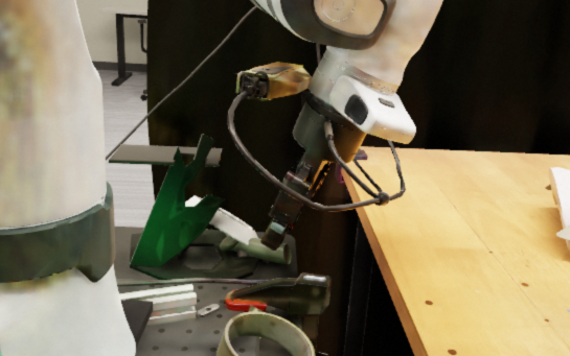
1. what is distance of point [174, 202] to the camera
about 60.8 centimeters
2. Out of point [485, 322] and point [74, 258], which is closer in?
point [74, 258]
3. What is the distance between the camera and point [300, 164]?
about 58.2 centimeters
4. What distance is point [183, 128] from the camera at?
about 107.7 centimeters
5. What distance is there between point [183, 128] and point [192, 18]?
about 21.0 centimeters
6. How much distance separates the camera from point [192, 18]?
about 100.8 centimeters
7. From where this photo was taken, how far away is point [566, 109]?
about 114.3 centimeters
